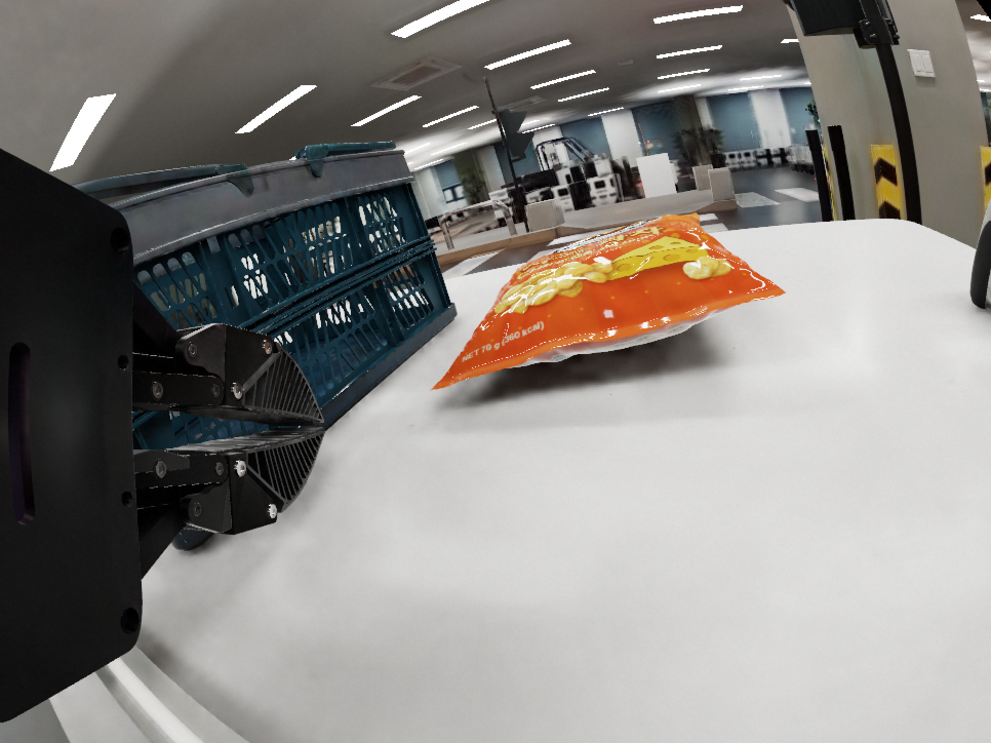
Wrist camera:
Vertically, in the tool's frame, how far is it from the tool tip's line to the orange snack bag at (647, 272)? (in inches) A rough figure will do. Leave out the unit. Count up as positive. 3
Out of the surface at (309, 181) and the surface at (537, 394), which is closer to the end effector? surface at (537, 394)
Which vertical way does the arm shift, in its camera's picture, to aim straight at the surface at (639, 278)? up
is the orange snack bag on the gripper's right side Yep.
